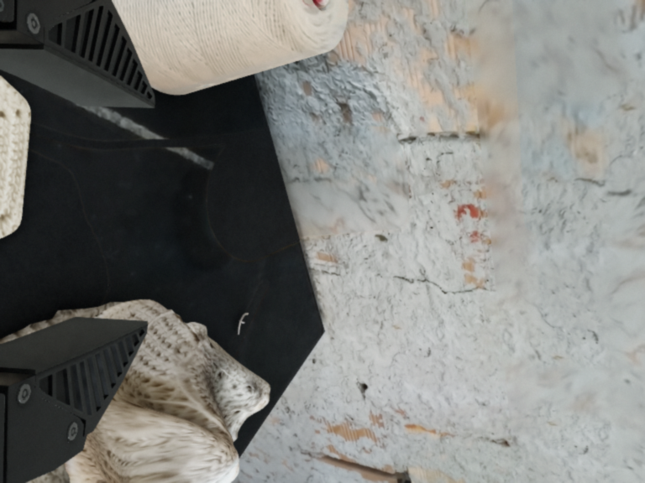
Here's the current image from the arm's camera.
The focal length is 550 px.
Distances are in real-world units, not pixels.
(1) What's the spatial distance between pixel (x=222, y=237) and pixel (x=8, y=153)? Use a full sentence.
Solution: A straight line from pixel (x=222, y=237) to pixel (x=8, y=153) would be 0.24 m long.
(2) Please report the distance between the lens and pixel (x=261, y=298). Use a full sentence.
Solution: The depth at pixel (x=261, y=298) is 0.64 m.
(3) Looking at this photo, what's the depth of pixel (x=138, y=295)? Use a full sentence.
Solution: From the look of it, pixel (x=138, y=295) is 0.48 m from the camera.
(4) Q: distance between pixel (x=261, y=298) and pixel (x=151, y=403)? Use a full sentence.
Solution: distance from pixel (x=261, y=298) to pixel (x=151, y=403) is roughly 0.23 m
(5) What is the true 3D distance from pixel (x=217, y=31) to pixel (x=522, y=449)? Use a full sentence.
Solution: The estimated distance from pixel (x=522, y=449) to pixel (x=217, y=31) is 0.66 m.
